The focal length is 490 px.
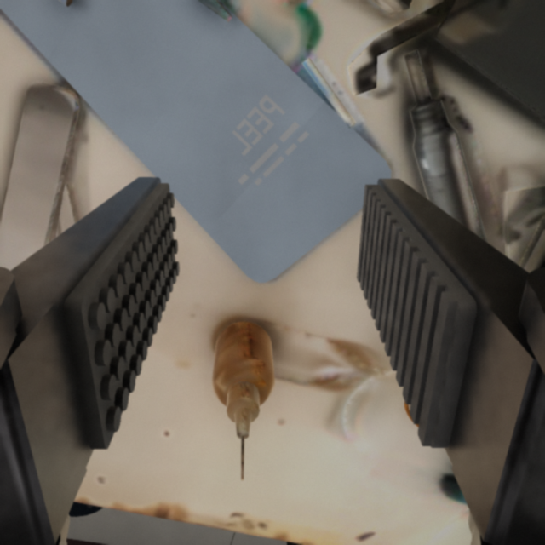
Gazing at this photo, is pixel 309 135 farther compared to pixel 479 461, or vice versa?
pixel 309 135

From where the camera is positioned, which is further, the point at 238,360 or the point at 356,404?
the point at 356,404

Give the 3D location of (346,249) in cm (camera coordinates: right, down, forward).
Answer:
(3.0, -0.9, 19.9)

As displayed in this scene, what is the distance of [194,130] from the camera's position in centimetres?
17.6

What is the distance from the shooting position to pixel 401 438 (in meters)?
0.238

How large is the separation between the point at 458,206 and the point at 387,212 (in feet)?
0.346

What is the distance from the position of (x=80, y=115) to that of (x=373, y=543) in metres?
0.253

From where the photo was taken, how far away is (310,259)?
0.200 metres

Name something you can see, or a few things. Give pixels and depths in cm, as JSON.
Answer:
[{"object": "amber flux bottle", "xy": [246, 346], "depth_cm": 18.8}, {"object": "grey screwdriver", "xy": [434, 128], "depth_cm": 17.0}]

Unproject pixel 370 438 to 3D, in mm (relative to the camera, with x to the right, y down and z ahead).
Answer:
(47, 80, 237)

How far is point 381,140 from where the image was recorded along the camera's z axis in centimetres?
18.3

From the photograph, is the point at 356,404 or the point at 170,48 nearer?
the point at 170,48

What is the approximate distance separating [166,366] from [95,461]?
65 millimetres

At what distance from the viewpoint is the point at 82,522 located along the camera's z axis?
1230 millimetres

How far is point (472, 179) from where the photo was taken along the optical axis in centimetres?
19.0

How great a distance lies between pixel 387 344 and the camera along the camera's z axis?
0.083 m

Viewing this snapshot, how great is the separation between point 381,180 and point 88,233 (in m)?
0.060

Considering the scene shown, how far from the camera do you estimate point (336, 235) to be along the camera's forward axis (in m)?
0.196
